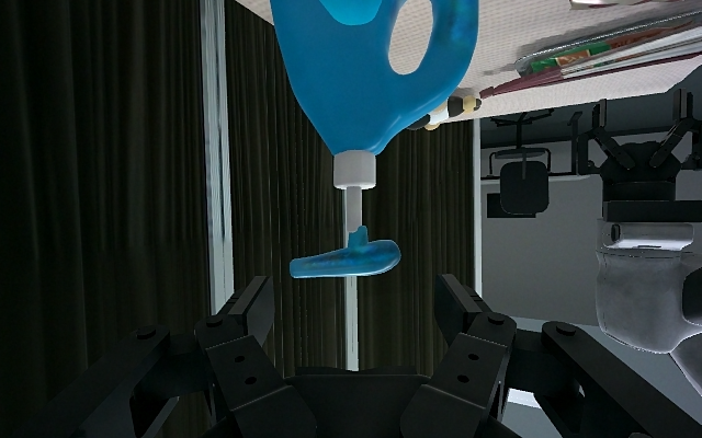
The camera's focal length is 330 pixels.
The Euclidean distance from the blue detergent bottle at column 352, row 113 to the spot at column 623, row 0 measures 14.7 inches.
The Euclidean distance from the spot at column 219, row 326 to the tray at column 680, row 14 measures 25.4 inches.
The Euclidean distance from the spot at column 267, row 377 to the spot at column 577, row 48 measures 27.1 inches.
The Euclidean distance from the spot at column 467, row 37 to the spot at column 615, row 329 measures 18.0 inches.
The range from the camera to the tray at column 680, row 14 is 16.9 inches.
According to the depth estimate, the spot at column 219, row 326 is 4.1 inches from the camera.
